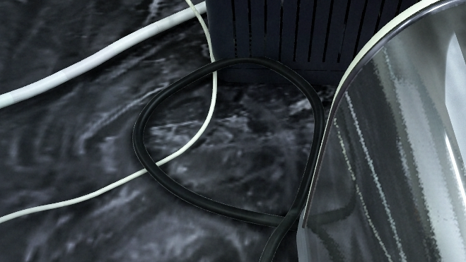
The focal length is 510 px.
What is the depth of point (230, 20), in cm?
32.2
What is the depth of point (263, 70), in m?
0.36
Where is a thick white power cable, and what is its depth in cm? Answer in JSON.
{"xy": [146, 30], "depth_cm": 38.6}
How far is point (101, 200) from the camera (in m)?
0.32
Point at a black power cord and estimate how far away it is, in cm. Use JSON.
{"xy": [271, 246], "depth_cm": 27.6}
